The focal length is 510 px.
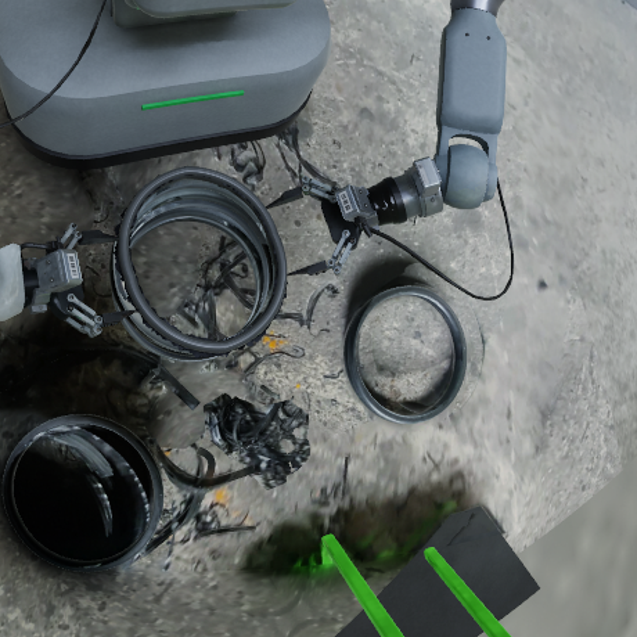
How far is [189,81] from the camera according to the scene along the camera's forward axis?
2.132ft

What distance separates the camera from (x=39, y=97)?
0.578 meters

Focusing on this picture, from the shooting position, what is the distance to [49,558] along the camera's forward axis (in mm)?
661

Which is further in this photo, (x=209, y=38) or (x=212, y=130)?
(x=212, y=130)

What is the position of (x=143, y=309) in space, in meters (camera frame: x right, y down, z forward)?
(-0.226, -0.010, 0.632)

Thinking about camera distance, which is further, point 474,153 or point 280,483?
point 280,483

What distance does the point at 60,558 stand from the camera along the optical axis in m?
0.675

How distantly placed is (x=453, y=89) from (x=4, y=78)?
0.647m

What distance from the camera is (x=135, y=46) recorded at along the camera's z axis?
0.609 m

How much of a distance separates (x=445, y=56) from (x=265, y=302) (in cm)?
45.5

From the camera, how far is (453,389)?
0.978m

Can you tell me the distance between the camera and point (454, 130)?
0.678 m

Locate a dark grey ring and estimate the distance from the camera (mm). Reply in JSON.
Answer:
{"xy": [252, 337], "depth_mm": 682}

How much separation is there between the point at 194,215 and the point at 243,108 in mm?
200

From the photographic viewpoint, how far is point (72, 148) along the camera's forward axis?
2.277ft

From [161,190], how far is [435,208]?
39.5cm

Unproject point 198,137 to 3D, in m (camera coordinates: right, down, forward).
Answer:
(-0.196, -0.304, 0.800)

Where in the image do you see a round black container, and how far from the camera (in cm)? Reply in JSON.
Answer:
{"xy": [51, 423], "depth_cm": 70.1}

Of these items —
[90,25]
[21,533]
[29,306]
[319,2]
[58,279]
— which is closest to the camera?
[58,279]
